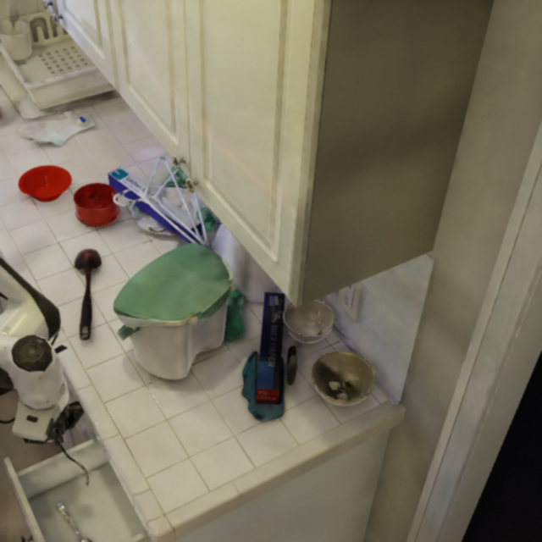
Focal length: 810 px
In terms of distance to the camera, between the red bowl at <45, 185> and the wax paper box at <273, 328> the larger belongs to the red bowl.
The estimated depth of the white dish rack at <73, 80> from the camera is 2.62 m.
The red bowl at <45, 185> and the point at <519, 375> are 1.49 m apart.
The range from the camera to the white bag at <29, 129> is 2.58 m.
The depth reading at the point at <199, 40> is 1.37 m.
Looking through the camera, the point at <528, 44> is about 1.17 m away.
